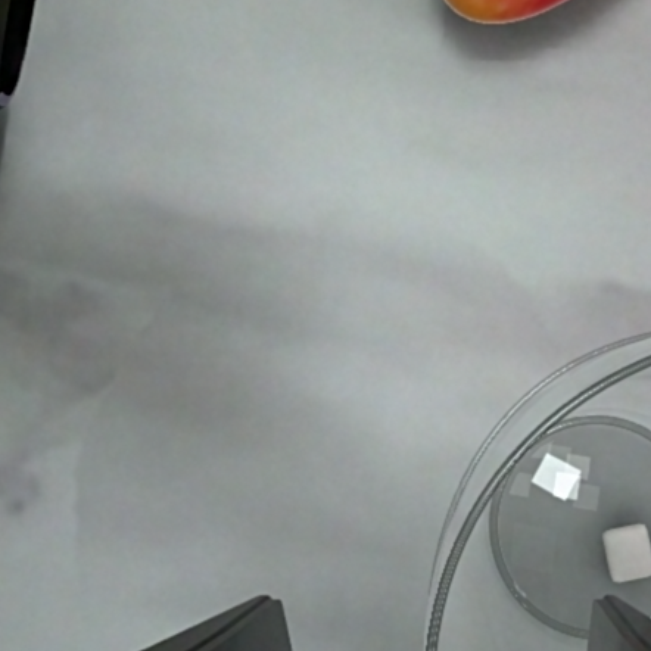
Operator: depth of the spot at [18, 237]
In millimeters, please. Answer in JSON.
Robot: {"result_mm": 272}
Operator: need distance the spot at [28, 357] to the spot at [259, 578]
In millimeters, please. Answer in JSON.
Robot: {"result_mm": 95}
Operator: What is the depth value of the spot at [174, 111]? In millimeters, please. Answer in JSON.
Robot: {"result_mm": 268}
